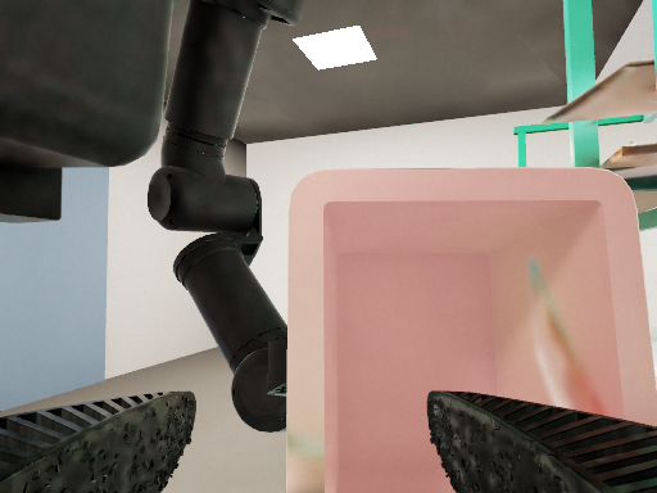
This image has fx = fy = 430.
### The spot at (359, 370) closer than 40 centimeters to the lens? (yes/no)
yes

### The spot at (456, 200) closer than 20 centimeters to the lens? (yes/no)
yes

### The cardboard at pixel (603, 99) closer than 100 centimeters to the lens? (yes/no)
yes

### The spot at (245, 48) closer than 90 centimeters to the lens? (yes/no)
yes

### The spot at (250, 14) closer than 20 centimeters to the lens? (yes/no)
no

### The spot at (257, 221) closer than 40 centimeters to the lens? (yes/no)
no

